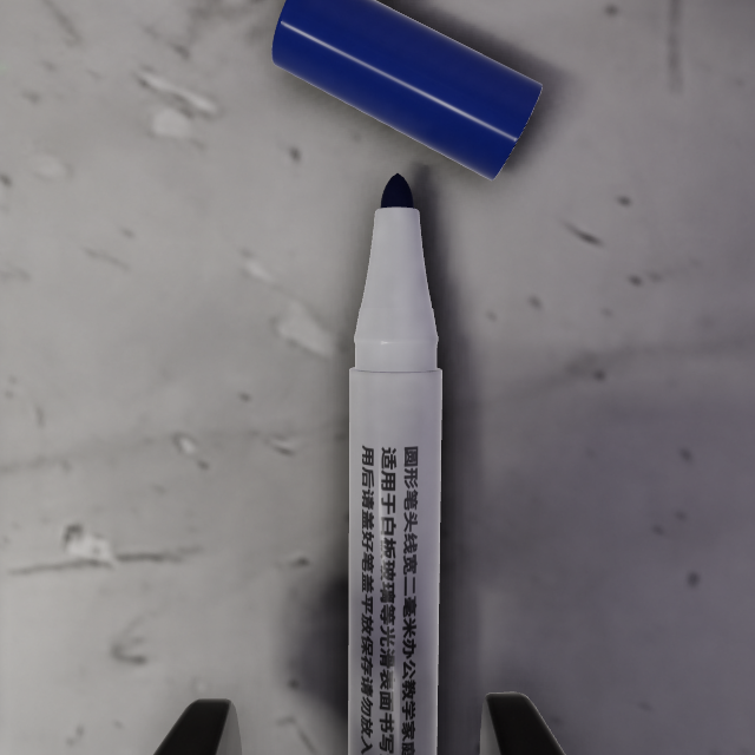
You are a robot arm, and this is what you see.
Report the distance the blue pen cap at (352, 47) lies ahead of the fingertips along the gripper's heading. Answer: Roughly 3.7 centimeters.
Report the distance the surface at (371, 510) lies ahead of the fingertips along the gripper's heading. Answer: Roughly 1.6 centimeters.
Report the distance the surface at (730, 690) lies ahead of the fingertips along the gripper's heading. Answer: Roughly 1.7 centimeters.
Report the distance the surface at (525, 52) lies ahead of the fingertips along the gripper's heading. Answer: Roughly 5.1 centimeters.
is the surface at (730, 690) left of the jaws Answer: No
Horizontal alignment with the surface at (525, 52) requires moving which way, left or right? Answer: The surface at (525, 52)? right.
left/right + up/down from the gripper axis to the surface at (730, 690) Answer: Move the gripper 5.9 centimeters right and 1.1 centimeters down.
